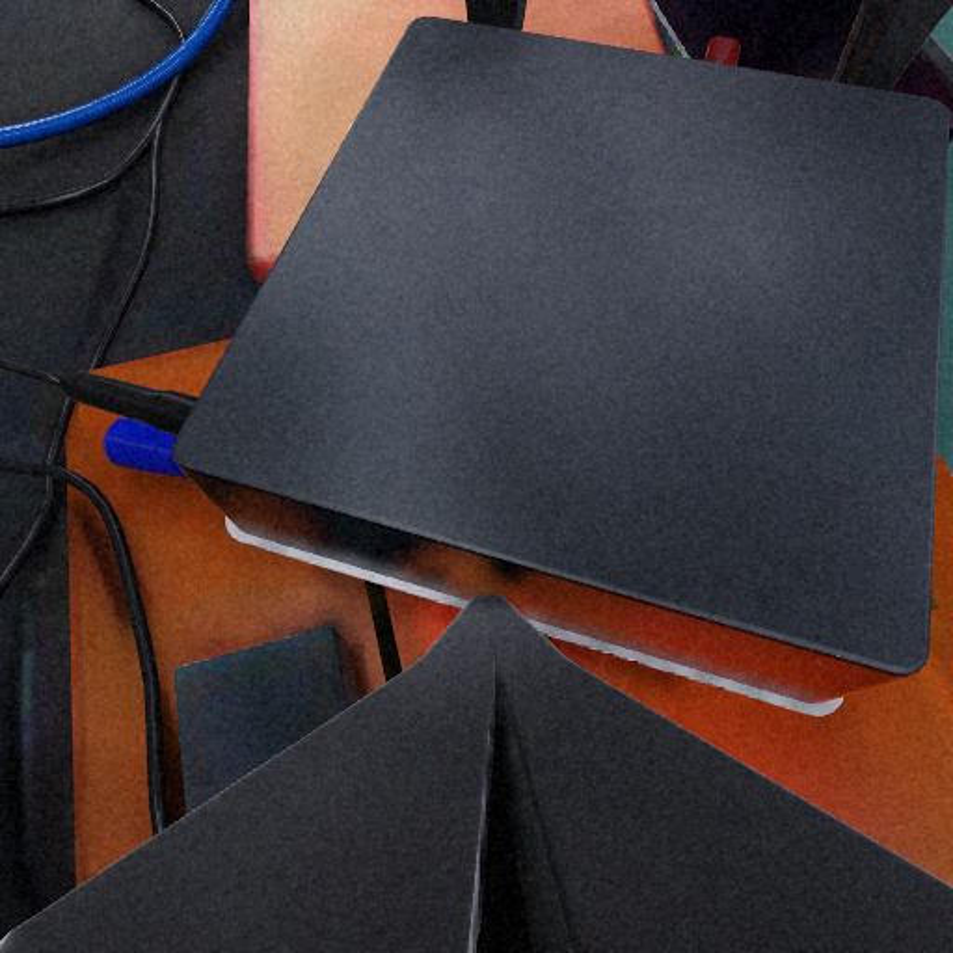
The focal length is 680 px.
Prompt: Should the end effector go left or right so it's aligned with the blue cable @ (x=13, y=133)?
Response: left

Prompt: To get the blue cable @ (x=13, y=133) straight ahead of the gripper, up or down in its camera view?
Response: up

Prompt: Find the gripper displacement, left-right and up-down in the camera view, that aligns it with the spot at (x=657, y=125). Give it in cm.
Response: right 3.1 cm and up 7.1 cm

Prompt: Hey, is the spot at (x=53, y=484) within 6 cm of your fingertips right now? True or false?
Response: false

